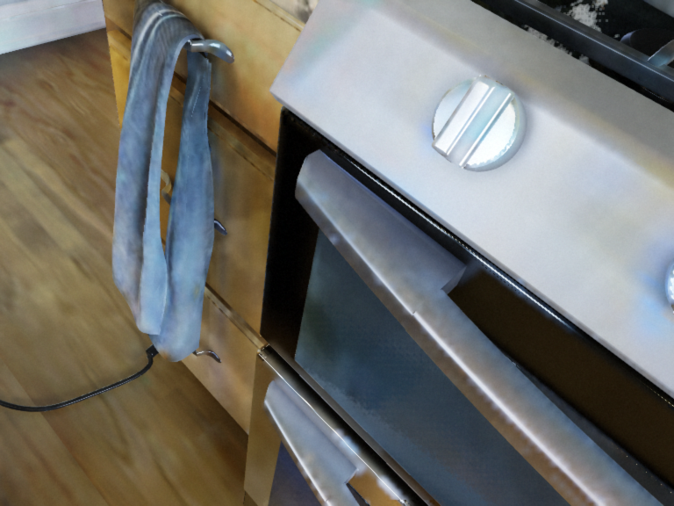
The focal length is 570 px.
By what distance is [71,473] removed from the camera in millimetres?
986

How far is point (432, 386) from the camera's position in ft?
1.271

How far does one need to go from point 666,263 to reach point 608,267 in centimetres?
2.3

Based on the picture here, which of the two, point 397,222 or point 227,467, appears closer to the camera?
point 397,222

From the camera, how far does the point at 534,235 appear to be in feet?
0.889

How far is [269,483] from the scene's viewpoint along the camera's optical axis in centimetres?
74.7

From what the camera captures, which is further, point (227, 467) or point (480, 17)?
point (227, 467)

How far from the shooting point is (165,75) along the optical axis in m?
0.495

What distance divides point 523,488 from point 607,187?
0.216 metres

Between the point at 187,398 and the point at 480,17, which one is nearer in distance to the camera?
the point at 480,17

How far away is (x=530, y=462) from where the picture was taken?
10.12 inches

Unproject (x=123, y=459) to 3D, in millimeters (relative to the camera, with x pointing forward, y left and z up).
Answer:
(1015, 382, -370)

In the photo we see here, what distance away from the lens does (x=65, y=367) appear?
111.0 centimetres

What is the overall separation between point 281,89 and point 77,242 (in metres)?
1.133

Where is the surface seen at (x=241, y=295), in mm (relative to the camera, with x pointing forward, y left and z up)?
(704, 118, -53)

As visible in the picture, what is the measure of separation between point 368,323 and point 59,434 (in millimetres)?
857

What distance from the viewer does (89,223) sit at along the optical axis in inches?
53.51
